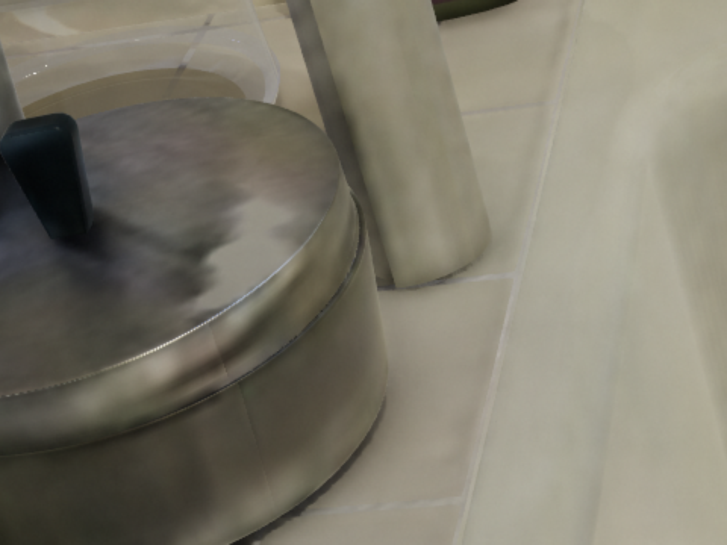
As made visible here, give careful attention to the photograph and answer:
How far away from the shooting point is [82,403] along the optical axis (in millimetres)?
535

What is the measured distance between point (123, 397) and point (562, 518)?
0.121m

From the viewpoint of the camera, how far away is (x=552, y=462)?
22.42 inches

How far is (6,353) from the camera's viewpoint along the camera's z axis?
1.802ft

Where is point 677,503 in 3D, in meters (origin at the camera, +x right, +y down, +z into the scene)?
(0.103, 0.076, 0.674)

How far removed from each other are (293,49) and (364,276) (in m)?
0.276

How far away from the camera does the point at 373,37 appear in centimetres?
62.0

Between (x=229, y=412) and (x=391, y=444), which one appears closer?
(x=229, y=412)

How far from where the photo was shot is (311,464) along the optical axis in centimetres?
57.5

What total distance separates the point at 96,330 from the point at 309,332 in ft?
0.188

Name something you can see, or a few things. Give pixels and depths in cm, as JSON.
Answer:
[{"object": "metal lid", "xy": [124, 265], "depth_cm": 57.0}]

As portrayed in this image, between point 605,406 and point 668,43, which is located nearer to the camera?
point 605,406

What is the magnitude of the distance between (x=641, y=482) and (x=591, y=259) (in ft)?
0.244

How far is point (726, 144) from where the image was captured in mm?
752

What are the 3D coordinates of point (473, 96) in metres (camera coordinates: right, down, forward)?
(0.041, -0.066, 0.770)

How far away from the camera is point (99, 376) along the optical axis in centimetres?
53.1

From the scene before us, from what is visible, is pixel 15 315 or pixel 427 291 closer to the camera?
pixel 15 315

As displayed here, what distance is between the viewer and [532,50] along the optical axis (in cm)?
79.0
